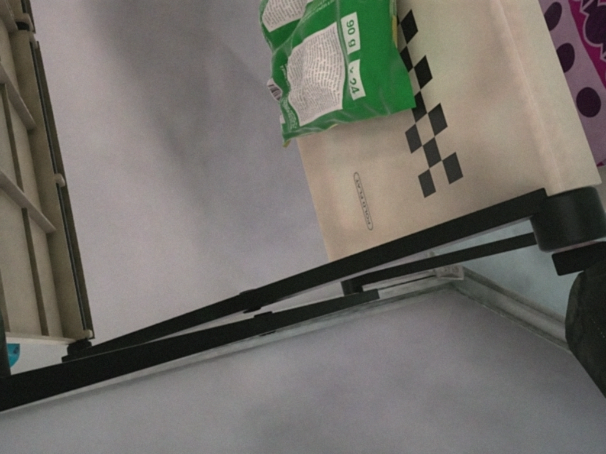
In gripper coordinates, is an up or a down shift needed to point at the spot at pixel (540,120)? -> Down.
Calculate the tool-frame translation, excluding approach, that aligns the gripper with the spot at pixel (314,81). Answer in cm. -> Right by 0.9 cm / down by 2.4 cm.
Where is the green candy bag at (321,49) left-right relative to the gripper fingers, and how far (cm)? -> Right by 1.3 cm.
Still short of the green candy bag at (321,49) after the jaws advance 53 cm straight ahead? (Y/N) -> N.
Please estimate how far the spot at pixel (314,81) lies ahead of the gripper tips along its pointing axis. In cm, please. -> Approximately 22.9 cm.
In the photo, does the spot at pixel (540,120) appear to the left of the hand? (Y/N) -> N.
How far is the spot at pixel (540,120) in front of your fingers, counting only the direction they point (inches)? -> Approximately 4.9 in.
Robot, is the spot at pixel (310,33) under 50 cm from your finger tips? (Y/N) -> Y.
